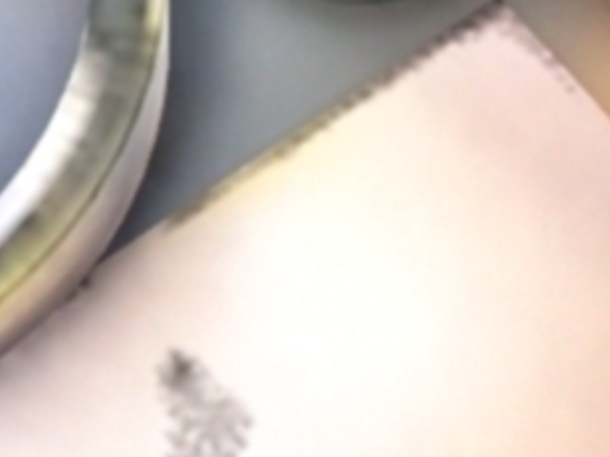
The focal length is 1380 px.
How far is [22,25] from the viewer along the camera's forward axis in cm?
13.8

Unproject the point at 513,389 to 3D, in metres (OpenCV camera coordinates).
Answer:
(0.019, 0.015, 0.129)

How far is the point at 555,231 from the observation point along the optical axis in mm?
135

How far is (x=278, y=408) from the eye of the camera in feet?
0.41

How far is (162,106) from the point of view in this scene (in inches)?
5.35

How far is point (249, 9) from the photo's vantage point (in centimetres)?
14.1

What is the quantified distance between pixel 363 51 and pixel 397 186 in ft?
0.05

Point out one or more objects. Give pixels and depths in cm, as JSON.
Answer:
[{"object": "ring", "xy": [17, 283], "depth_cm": 11.5}]

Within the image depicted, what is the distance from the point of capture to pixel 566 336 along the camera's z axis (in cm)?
13.1

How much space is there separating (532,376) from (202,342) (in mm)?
31

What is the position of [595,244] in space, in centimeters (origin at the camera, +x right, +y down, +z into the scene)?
(2.8, 0.2, 13.5)

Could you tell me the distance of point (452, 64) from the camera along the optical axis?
0.14 meters

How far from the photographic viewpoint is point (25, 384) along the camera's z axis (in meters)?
0.12
